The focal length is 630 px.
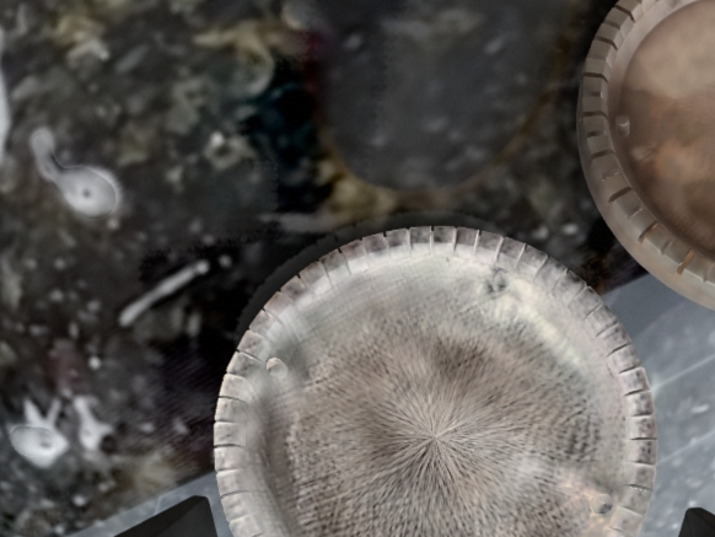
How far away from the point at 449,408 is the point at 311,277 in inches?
1.43

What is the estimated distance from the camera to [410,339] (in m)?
0.12

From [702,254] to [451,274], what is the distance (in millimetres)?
49

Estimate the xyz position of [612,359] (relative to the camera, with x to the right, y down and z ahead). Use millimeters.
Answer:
(47, 16, 109)

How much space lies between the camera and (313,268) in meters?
0.12

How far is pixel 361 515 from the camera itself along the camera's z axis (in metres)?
0.11

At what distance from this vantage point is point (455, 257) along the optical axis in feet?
0.41

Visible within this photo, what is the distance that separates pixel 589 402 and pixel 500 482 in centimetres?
2.3

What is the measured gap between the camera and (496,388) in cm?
11.3

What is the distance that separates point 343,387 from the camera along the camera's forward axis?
0.384ft

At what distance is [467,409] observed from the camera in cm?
11.2

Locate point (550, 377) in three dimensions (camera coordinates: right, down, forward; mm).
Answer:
(36, 20, 113)

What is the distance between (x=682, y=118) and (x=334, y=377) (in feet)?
0.28

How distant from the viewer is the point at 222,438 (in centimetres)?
11.3

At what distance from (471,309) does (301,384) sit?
1.42 inches

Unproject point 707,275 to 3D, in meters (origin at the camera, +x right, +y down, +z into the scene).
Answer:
(0.061, 0.000, 0.099)

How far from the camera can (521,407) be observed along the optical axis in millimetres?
111

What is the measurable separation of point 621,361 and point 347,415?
0.05 m
